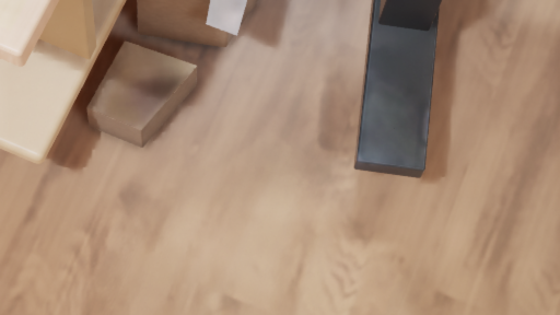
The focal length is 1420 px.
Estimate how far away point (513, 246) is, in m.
1.669
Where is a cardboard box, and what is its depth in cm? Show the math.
Position in the image: (126, 103)
Edge pixels: (117, 137), (164, 54)
Size in pixels = √((164 − 117)² + (137 − 54)²) = 95 px
Actual size ≈ 11.2 cm
Distance = focal length × actual size ÷ size in pixels = 1420 × 11.2 ÷ 95 = 167.4 cm
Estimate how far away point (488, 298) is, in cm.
164.5
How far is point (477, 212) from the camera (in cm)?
168.0
